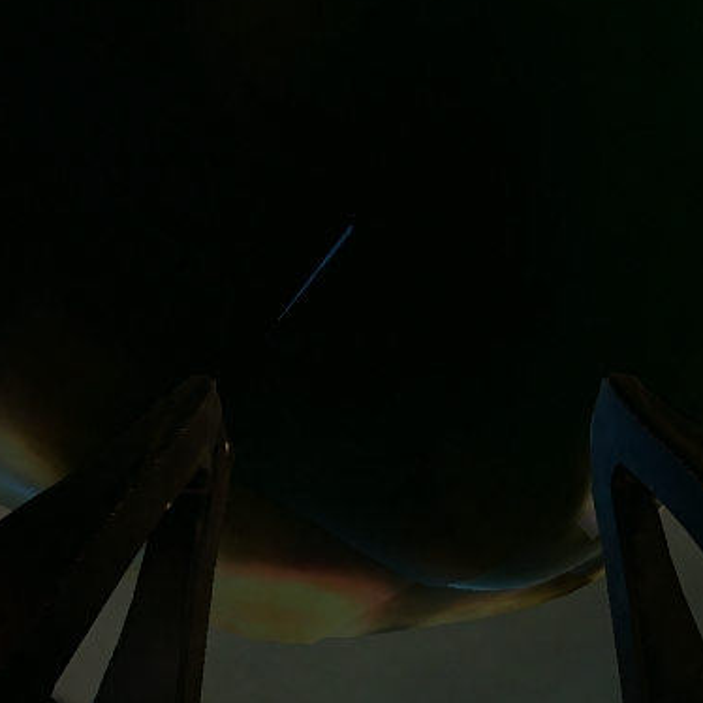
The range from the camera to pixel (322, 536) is one hundred sixty-one millimetres.
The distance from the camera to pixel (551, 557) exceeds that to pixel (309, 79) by seventy-five millimetres.
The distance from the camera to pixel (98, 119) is eighty-seven millimetres.
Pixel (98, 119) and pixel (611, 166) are eighty-seven millimetres apart.
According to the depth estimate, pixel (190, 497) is eighty-six millimetres from the camera.
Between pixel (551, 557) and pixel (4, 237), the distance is one hundred fifty-one millimetres.
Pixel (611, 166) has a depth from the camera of ninety-five millimetres.
